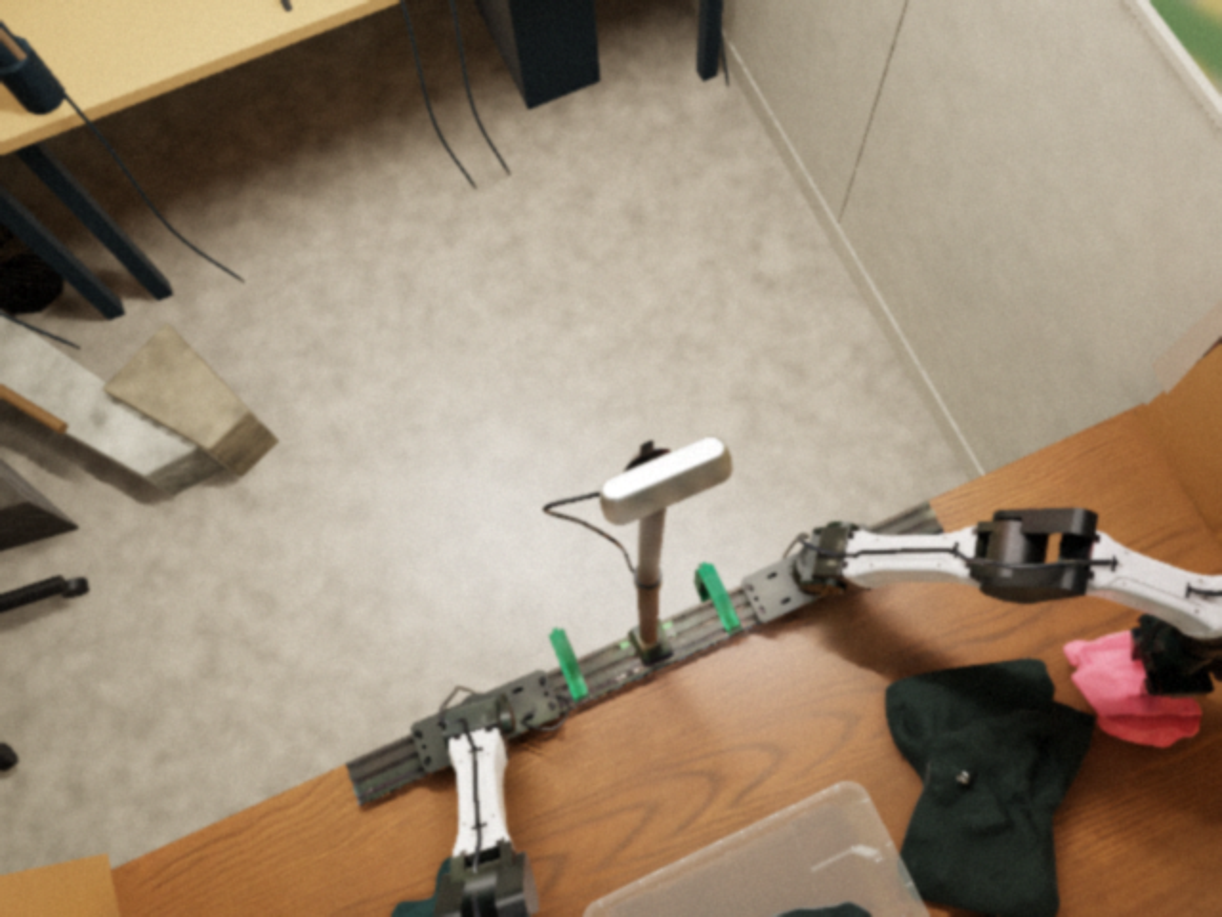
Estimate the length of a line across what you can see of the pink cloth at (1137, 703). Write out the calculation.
Real size ≈ 17.4 cm
Edges: (1078, 640), (1173, 741)
Size in pixels = √((1173 − 1078)² + (741 − 640)²) = 139 px
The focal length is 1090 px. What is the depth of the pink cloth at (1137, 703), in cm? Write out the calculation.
Distance = focal length × real size ÷ size in pixels = 1090 × 17.4 ÷ 139 = 136.4 cm
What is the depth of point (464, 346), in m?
2.525
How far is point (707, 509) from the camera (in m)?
2.380
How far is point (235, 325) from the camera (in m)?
2.565
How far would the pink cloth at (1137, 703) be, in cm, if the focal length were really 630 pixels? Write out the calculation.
Distance = focal length × real size ÷ size in pixels = 630 × 17.4 ÷ 139 = 78.9 cm
